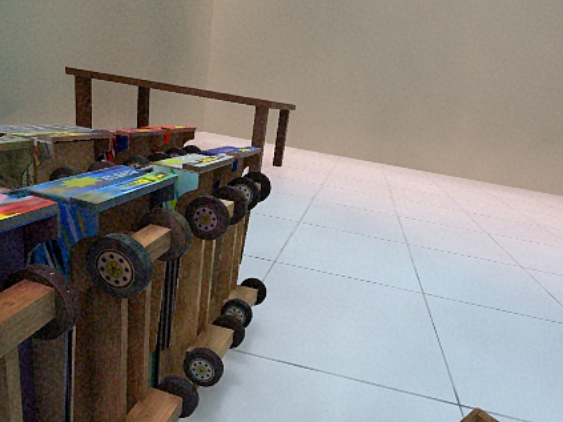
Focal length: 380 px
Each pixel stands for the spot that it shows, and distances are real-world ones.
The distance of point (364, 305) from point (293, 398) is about 35.7cm.
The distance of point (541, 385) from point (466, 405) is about 19.2cm.
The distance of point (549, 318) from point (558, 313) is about 6.5cm.
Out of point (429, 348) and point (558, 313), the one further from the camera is point (558, 313).
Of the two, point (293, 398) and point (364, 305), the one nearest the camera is point (293, 398).
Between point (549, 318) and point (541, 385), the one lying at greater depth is point (549, 318).
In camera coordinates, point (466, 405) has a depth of 58.6cm.
